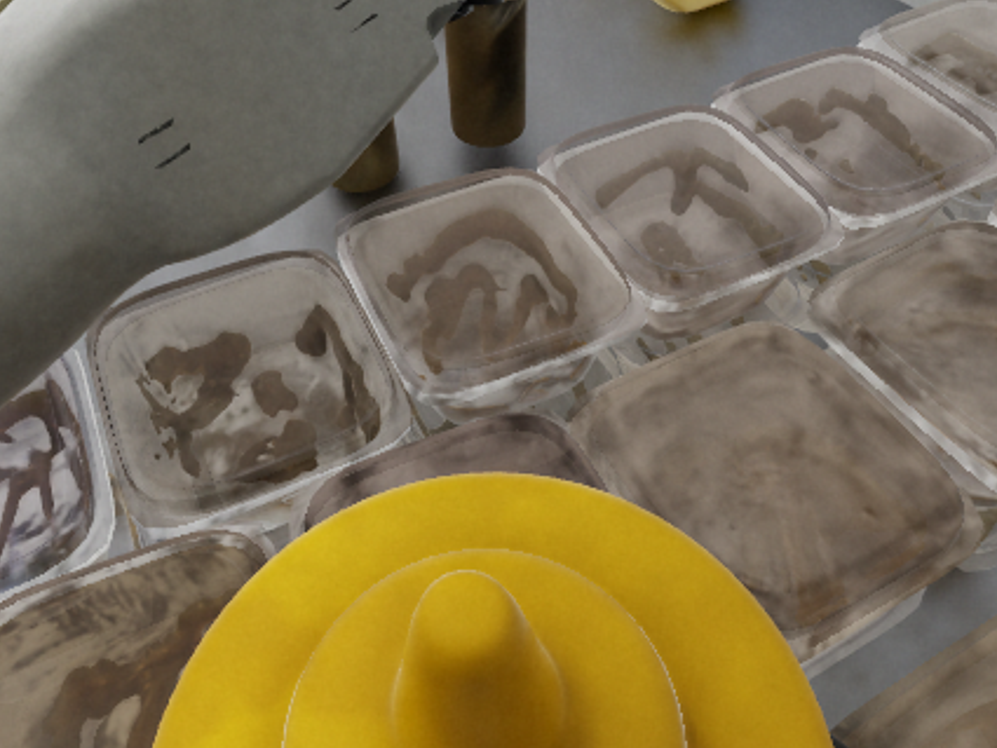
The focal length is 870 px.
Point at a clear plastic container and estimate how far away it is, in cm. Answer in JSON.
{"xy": [733, 216], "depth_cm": 41.8}
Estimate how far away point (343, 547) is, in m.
0.080
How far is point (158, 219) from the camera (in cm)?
27.4
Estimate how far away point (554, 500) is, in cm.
8.2
